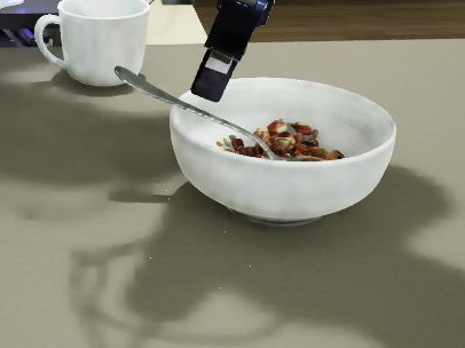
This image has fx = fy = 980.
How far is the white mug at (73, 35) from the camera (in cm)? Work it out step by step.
Real size ~ 10.8 cm
Edge pixels: (34, 31), (145, 44)
Size in the image = sqrt((145 - 34)**2 + (44 - 31)**2) = 112 px
Distance from the camera = focal length * real size / size in the image = 980 * 10.8 / 112 = 94.5 cm
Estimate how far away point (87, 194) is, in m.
0.744
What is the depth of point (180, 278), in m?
0.634
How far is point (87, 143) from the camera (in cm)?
83.1
